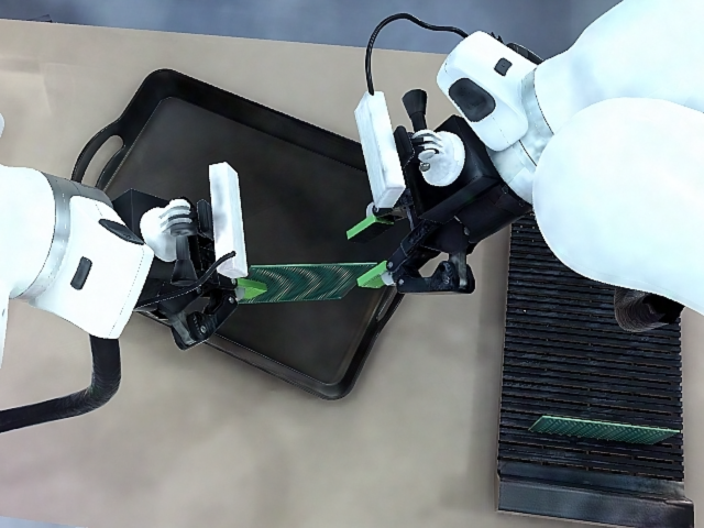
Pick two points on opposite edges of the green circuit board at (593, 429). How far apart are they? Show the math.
True size: about 12.1 cm
Edge pixels: (534, 423), (667, 437)
Apparent size = sqrt((667 - 534)^2 + (437 - 423)^2) = 134 px
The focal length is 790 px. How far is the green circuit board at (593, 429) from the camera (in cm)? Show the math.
Distance = focal length * true size / apparent size = 790 * 12.1 / 134 = 71.3 cm
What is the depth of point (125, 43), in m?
1.010
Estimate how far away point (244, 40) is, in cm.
100.3
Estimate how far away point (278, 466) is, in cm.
81.0
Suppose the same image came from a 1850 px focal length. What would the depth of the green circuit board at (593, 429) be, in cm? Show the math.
Distance = focal length * true size / apparent size = 1850 * 12.1 / 134 = 167.1 cm
